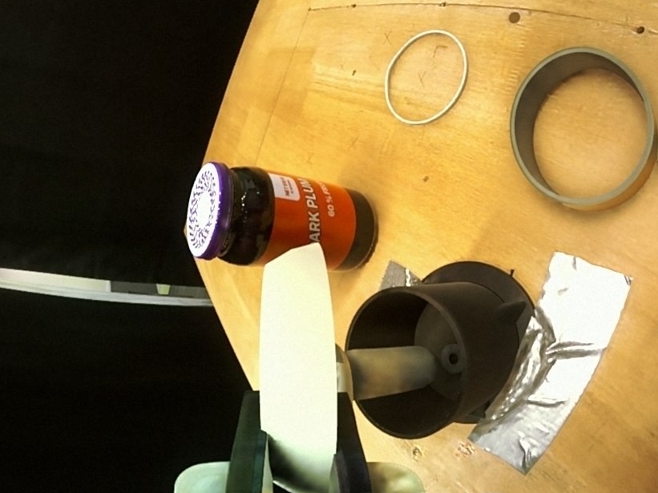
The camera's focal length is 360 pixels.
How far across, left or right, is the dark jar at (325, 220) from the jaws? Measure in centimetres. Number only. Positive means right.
+2.1
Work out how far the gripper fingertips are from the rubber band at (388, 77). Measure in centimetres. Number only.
26.5
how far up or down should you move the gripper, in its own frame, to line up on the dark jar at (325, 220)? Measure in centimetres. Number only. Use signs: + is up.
+2.0
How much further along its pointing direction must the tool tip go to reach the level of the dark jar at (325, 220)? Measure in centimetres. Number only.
15.9
